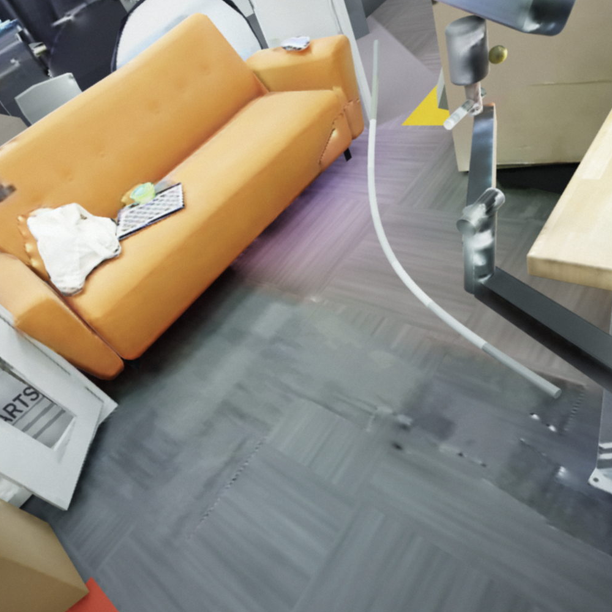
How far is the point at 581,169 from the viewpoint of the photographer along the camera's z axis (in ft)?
2.67

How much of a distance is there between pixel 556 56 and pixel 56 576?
2.15 metres

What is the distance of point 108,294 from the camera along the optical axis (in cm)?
181.8

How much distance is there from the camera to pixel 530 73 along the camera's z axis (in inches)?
63.02

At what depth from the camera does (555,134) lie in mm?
1687

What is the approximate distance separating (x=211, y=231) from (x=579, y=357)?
1.89 meters

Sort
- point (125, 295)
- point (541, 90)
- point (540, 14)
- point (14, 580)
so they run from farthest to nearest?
point (125, 295), point (541, 90), point (14, 580), point (540, 14)

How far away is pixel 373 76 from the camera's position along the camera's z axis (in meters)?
0.34

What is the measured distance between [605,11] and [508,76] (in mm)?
372

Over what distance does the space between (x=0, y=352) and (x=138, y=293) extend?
504 millimetres

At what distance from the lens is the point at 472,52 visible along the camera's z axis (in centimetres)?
35.6

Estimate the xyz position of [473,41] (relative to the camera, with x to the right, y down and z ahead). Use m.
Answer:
(0.122, -0.193, 0.351)

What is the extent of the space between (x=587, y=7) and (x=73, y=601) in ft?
7.43

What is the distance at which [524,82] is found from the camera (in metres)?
1.64

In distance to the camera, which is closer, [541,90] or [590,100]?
[590,100]

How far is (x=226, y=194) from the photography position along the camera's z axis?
203.4 centimetres

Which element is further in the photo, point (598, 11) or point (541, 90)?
point (541, 90)

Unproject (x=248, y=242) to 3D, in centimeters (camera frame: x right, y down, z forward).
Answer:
(-26.2, -28.8, 218.6)

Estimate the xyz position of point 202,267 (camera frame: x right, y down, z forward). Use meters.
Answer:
(-0.442, -0.165, 2.040)

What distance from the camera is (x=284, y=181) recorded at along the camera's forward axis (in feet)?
7.31

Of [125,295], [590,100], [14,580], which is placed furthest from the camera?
[125,295]

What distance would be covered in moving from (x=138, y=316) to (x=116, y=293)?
5.04 inches

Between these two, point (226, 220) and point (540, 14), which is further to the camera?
point (226, 220)
